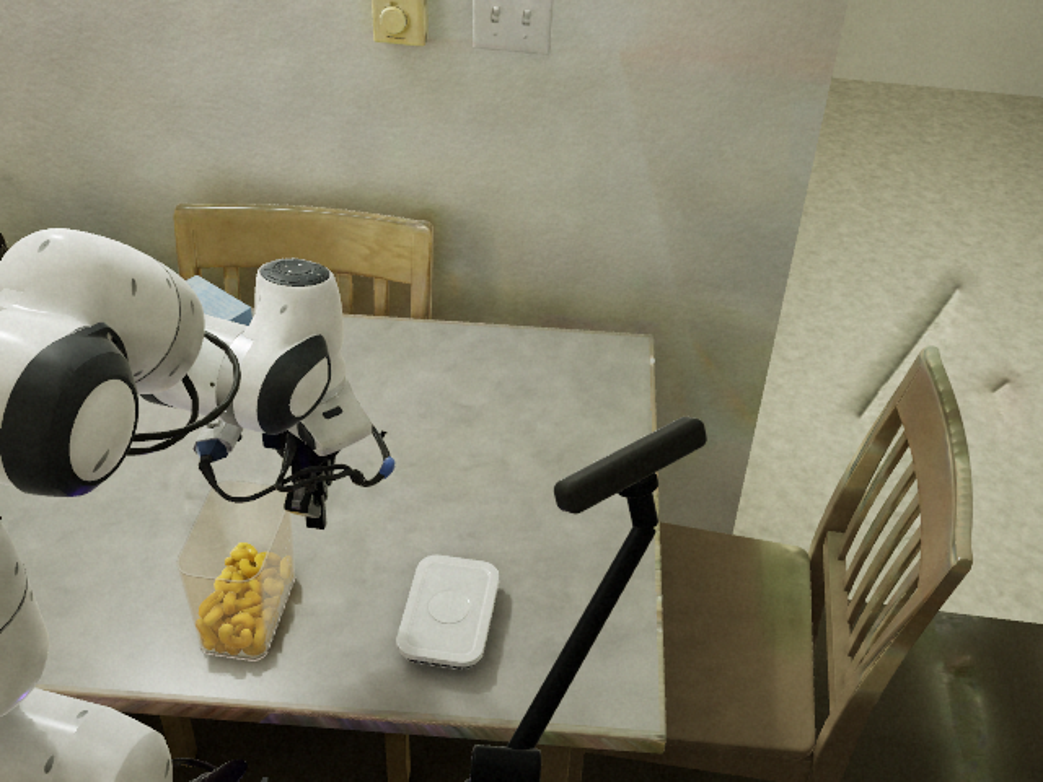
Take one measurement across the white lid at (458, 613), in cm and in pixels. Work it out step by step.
Actual size ~ 10.6 cm
Endpoints: (406, 602), (490, 620)
Size in the image = sqrt((490 - 406)**2 + (620 - 602)**2) = 86 px
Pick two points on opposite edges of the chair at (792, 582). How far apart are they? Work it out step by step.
Actual size ~ 71.6 cm
Endpoints: (679, 767), (937, 347)
Size in the image = sqrt((937 - 679)**2 + (767 - 347)**2) = 493 px
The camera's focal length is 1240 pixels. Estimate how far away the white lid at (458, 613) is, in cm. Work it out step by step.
Distance = focal length * actual size / size in the image = 1240 * 10.6 / 86 = 152.8 cm
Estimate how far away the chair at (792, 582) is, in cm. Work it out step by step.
Distance = focal length * actual size / size in the image = 1240 * 71.6 / 493 = 180.1 cm
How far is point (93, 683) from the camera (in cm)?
146.5
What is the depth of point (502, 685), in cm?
148.3
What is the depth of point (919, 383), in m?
1.766
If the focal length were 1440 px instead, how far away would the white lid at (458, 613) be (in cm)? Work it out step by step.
Distance = focal length * actual size / size in the image = 1440 * 10.6 / 86 = 177.5 cm
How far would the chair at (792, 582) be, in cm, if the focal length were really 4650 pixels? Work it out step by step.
Distance = focal length * actual size / size in the image = 4650 * 71.6 / 493 = 675.3 cm
